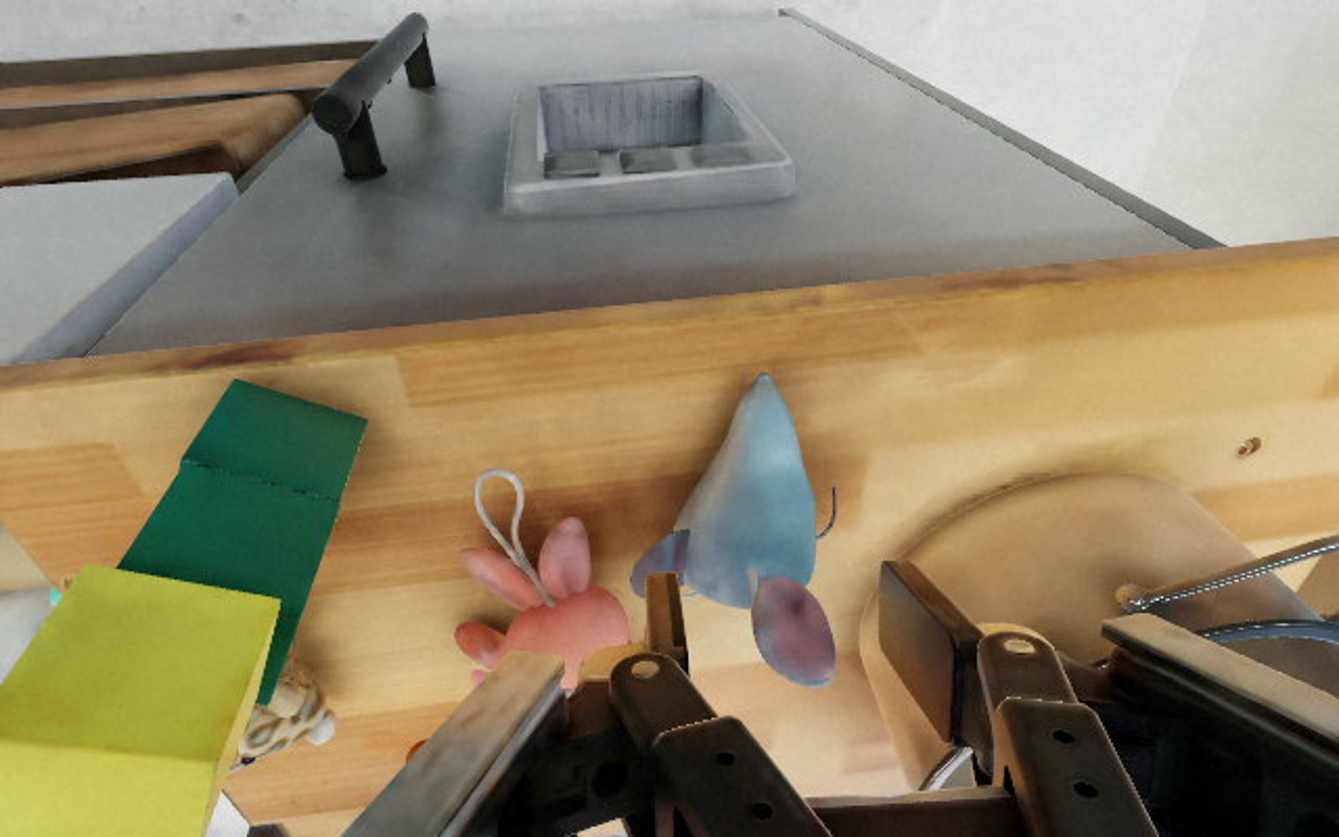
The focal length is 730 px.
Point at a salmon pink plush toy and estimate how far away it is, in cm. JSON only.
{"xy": [576, 626], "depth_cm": 18.8}
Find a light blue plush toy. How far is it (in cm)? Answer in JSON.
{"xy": [752, 561], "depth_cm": 17.6}
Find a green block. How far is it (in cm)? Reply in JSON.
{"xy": [310, 461], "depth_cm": 15.4}
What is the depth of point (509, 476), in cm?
17.1
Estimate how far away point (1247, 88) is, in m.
0.744
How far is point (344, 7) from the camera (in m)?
0.606
